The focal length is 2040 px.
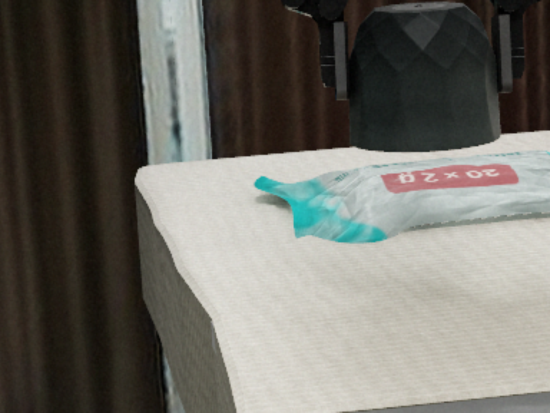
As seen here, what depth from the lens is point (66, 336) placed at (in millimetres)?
1655

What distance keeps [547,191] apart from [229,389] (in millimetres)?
354

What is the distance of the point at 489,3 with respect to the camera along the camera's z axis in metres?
1.712

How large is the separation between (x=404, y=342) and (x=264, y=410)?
0.116m

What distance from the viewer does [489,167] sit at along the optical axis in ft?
4.014

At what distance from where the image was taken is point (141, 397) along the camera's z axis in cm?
171.6

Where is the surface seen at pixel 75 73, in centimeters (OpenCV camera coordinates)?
(-16.0, -10.6, 163.2)

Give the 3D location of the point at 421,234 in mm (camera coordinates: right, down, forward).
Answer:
(84, 16, 1168)

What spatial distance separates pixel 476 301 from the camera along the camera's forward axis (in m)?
1.011

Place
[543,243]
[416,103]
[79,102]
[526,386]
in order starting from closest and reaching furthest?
1. [526,386]
2. [416,103]
3. [543,243]
4. [79,102]

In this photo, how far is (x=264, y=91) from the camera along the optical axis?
67.00 inches

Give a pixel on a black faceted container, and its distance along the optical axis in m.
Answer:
[394,101], 0.972 m

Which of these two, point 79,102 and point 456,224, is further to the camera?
point 79,102

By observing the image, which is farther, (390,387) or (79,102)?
(79,102)

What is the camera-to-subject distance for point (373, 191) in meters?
1.195

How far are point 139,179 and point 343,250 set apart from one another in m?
0.276

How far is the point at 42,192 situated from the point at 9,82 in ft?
0.312

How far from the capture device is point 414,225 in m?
1.175
